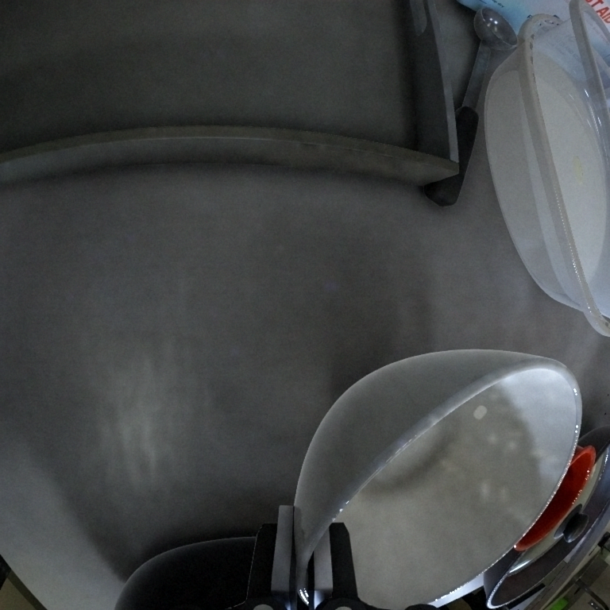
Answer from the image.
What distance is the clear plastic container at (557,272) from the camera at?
Roughly 146 mm from the viewpoint.
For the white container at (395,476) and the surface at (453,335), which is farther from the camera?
That would be the surface at (453,335).
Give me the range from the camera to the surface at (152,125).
Estimated at 122 mm.
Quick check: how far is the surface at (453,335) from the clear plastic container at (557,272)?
The distance is about 83 mm.
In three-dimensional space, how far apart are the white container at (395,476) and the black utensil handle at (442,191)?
162 mm
